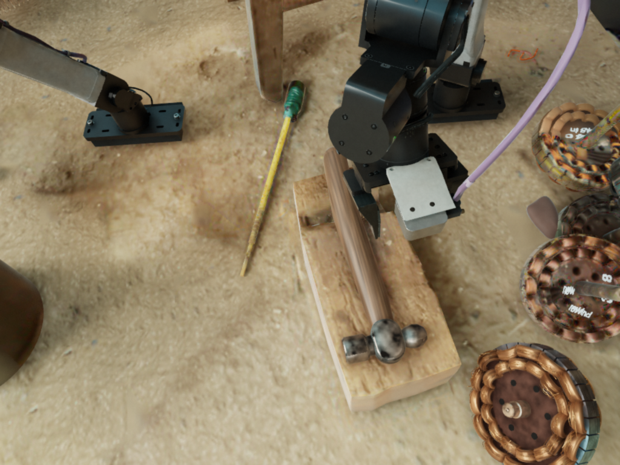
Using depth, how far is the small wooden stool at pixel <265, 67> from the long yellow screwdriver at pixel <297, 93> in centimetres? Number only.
8.6
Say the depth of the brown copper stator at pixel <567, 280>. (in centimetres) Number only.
70.0
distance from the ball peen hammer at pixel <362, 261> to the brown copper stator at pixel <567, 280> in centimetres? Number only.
31.6
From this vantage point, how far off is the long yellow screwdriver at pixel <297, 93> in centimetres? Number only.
95.6
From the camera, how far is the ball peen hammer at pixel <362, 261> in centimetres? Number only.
65.5
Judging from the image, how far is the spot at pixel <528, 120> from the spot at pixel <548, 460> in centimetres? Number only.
44.3
